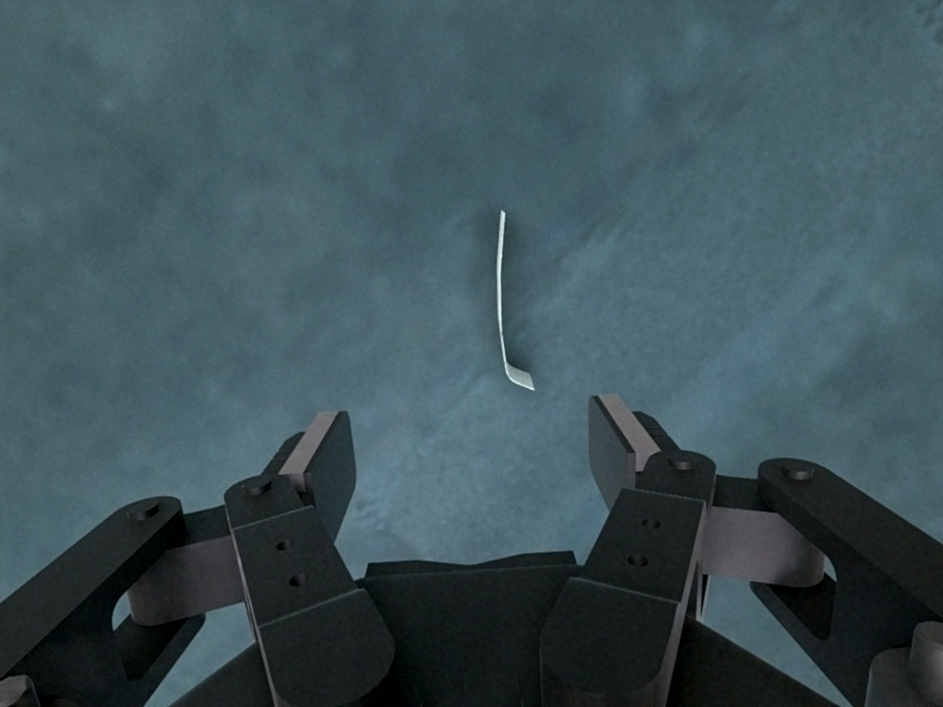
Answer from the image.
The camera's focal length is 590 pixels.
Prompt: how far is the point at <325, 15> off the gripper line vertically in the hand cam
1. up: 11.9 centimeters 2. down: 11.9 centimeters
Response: 1. up: 11.9 centimeters

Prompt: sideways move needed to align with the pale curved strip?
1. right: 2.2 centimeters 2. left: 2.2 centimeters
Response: 1. right: 2.2 centimeters

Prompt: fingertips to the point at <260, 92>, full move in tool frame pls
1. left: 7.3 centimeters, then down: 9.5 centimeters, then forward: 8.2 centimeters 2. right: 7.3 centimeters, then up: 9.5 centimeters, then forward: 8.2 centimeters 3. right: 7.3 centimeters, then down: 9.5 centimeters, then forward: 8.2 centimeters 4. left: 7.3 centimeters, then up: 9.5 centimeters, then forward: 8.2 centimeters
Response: 4. left: 7.3 centimeters, then up: 9.5 centimeters, then forward: 8.2 centimeters

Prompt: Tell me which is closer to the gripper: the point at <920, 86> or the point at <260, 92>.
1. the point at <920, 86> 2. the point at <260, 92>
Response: 2. the point at <260, 92>

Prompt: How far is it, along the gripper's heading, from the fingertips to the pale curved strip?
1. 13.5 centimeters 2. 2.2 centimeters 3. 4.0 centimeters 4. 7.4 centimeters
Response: 4. 7.4 centimeters

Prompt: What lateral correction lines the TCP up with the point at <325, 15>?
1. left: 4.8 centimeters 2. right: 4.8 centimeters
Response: 1. left: 4.8 centimeters

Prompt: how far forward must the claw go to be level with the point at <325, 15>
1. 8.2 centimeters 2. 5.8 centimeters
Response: 1. 8.2 centimeters

